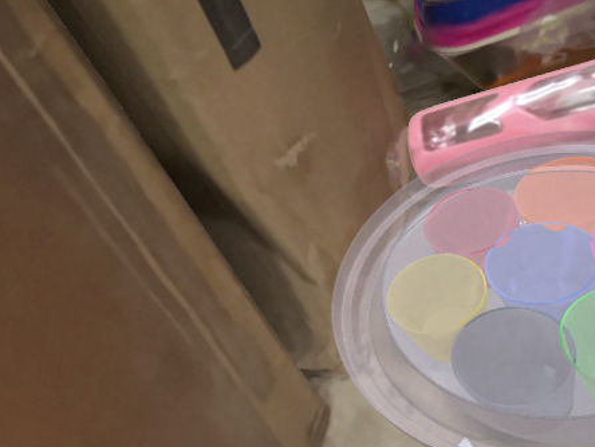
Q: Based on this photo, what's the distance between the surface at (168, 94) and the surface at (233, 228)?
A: 9.5 centimeters
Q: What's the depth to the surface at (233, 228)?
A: 35.9 centimeters
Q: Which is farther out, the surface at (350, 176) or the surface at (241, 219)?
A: The surface at (350, 176)
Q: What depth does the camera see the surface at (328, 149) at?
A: 46.0 centimeters
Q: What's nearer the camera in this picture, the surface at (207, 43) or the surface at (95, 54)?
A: The surface at (95, 54)
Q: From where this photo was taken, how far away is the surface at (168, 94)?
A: 31.0 centimeters
